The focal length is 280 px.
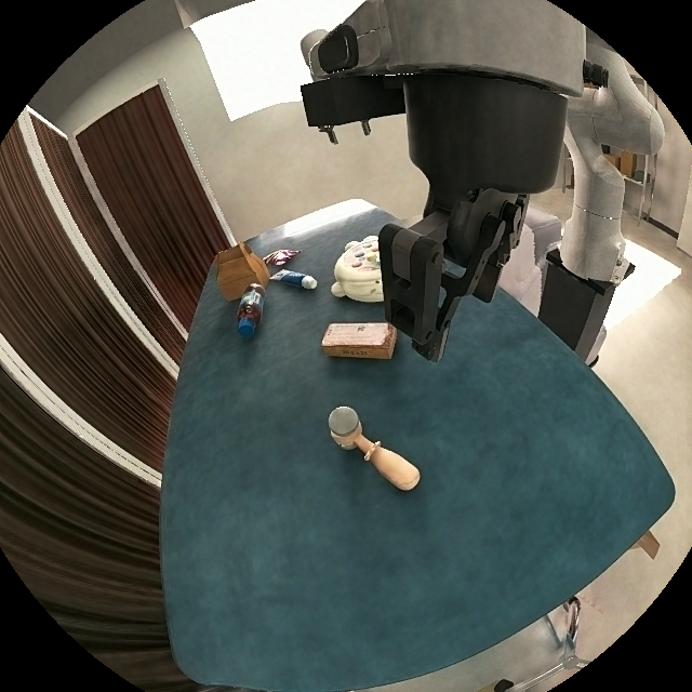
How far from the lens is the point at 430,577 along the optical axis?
202 mm

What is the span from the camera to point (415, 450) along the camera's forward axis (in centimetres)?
31.3

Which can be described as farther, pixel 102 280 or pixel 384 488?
pixel 102 280

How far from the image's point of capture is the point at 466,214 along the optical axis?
0.098 metres

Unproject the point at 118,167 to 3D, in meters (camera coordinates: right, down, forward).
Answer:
(-1.125, -0.884, 0.821)

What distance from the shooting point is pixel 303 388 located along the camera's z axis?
1.415 ft

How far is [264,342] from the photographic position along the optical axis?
0.546 meters

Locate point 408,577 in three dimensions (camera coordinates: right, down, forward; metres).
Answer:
(0.064, 0.238, 0.208)

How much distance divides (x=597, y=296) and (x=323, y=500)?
627mm

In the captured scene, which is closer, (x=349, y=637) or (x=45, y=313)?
(x=349, y=637)

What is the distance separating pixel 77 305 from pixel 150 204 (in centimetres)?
87.5

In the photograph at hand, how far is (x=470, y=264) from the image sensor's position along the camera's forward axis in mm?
121

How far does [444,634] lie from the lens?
0.494 feet

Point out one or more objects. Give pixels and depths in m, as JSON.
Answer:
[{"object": "mallet", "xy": [394, 465], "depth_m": 0.273}, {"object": "cardboard gable box", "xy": [235, 269], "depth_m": 0.674}, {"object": "drink bottle", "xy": [248, 302], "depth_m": 0.572}]

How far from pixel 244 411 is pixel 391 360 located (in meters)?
0.254

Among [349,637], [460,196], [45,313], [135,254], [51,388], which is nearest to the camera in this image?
[460,196]

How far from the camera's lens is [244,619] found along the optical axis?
7.65 inches

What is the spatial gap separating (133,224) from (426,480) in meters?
1.606
